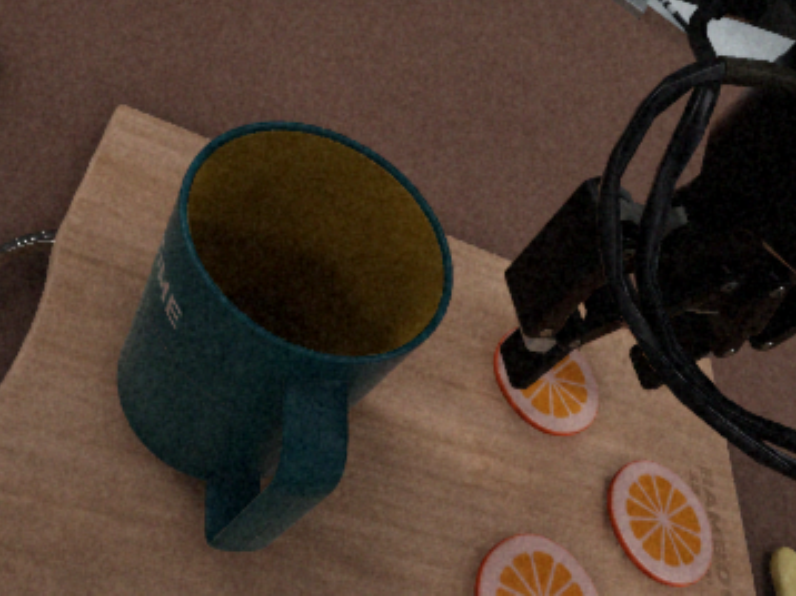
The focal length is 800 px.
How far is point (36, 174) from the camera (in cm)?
32.6
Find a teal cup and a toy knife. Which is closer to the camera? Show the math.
Teal cup: pixel (339, 294), depth ≈ 28.7 cm
Toy knife: pixel (785, 570), depth ≈ 39.1 cm
Comparison: 28.7 < 39.1
Closer to the camera: teal cup
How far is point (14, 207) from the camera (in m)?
0.313
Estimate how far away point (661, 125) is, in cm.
60.0
